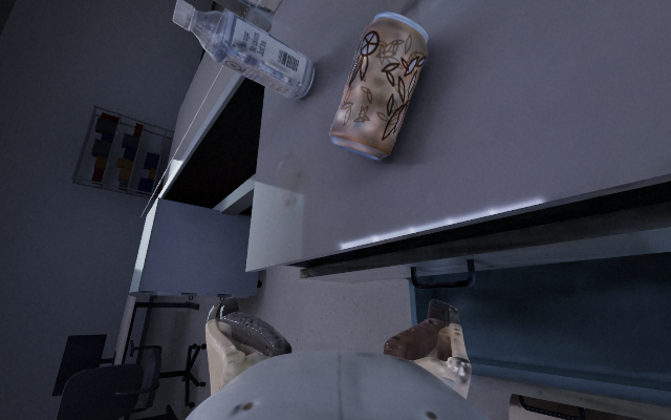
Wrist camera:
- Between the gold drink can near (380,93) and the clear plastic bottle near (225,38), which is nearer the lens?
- the gold drink can
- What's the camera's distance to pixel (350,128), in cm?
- 25.5 cm
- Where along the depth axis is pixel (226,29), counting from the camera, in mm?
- 384 mm
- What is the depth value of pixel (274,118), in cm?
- 57.1 cm
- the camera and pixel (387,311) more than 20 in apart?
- yes
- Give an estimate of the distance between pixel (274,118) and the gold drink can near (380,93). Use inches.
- 14.5 in
